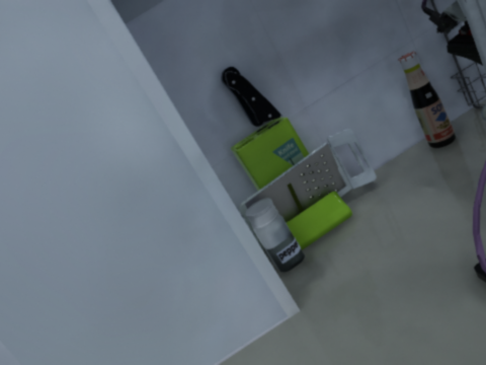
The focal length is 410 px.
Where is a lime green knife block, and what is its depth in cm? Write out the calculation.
Pixel: (258, 150)
Edge pixels: (244, 169), (297, 133)
Span in pixels = √((297 - 244)² + (169 - 133)²) = 64 px
True span ≈ 11.8 cm
Distance from the camera = focal length × true span / span in pixels = 410 × 11.8 / 64 = 75.6 cm
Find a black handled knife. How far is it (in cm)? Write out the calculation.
Pixel: (262, 115)
Edge pixels: (225, 74), (271, 120)
Span in pixels = √((271 - 225)² + (120 - 74)²) = 65 px
True span ≈ 11.7 cm
Distance from the camera = focal length × true span / span in pixels = 410 × 11.7 / 65 = 73.8 cm
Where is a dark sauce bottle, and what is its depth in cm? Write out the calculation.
Pixel: (442, 137)
Edge pixels: (411, 68), (444, 145)
Span in pixels = √((444 - 411)² + (145 - 68)²) = 84 px
True span ≈ 16.4 cm
Distance from the camera = focal length × true span / span in pixels = 410 × 16.4 / 84 = 80.0 cm
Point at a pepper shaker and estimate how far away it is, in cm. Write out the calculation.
Pixel: (273, 244)
Edge pixels: (255, 202), (294, 267)
Span in pixels = √((294 - 255)² + (267 - 202)²) = 76 px
True span ≈ 13.0 cm
Distance from the camera = focal length × true span / span in pixels = 410 × 13.0 / 76 = 70.1 cm
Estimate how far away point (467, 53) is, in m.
0.62
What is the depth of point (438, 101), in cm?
76.0
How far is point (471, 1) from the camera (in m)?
0.38
